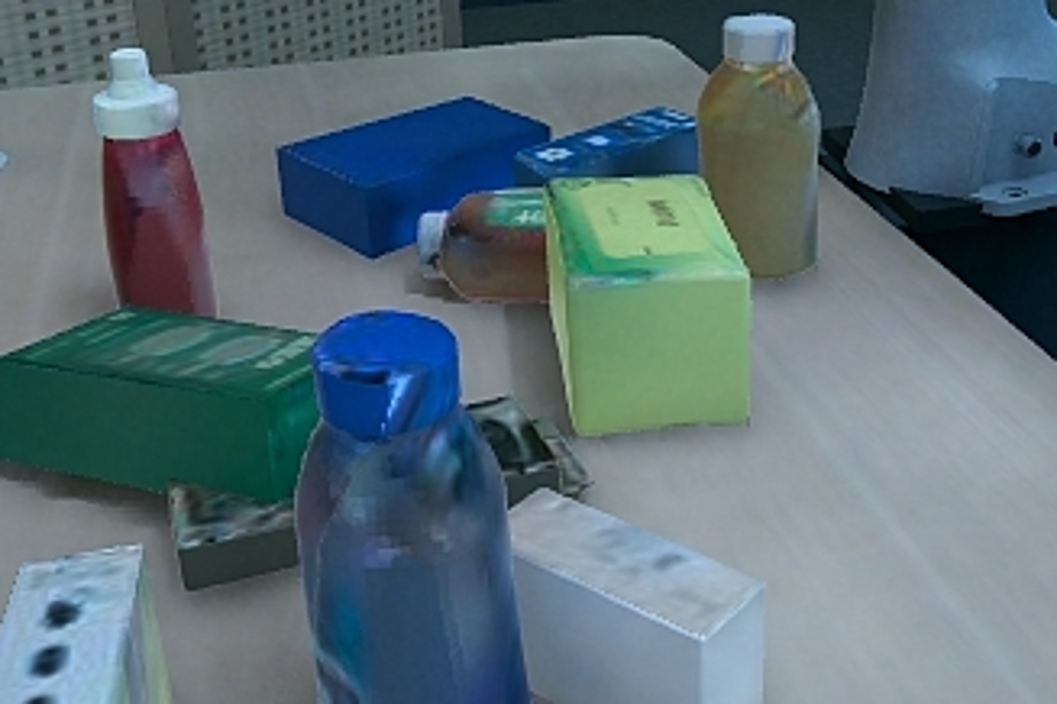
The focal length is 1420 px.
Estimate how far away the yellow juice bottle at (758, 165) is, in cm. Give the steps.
Physical span ~ 12.9 cm
Edges: (758, 64), (758, 280)
Span in the image = 280 - 64 = 216 px
Depth = focal length * physical span / span in the image = 1420 * 12.9 / 216 = 84.8 cm
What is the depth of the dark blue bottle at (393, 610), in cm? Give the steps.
Physical span ~ 6.2 cm
Edges: (307, 622), (517, 593)
Span in the image = sqrt((517 - 307)**2 + (622 - 593)**2) = 212 px
Depth = focal length * physical span / span in the image = 1420 * 6.2 / 212 = 41.5 cm
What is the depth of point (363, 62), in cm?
126.3
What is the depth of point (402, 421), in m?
0.396
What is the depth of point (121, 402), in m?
0.614
